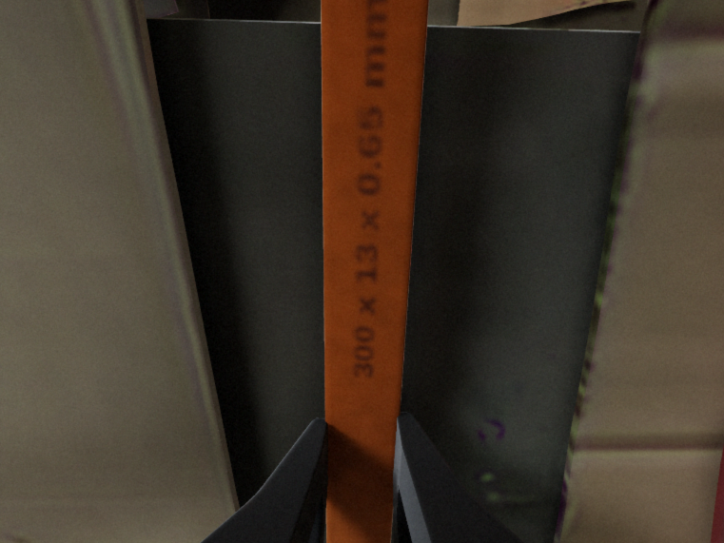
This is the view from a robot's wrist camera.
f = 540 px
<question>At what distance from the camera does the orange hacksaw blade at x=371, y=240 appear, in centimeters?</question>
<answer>Close to 8.8 cm.</answer>
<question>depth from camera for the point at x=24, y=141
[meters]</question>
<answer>About 0.089 m from the camera.</answer>
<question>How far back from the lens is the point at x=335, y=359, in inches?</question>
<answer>3.9 in, roughly.</answer>
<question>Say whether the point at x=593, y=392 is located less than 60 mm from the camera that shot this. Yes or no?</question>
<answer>no</answer>
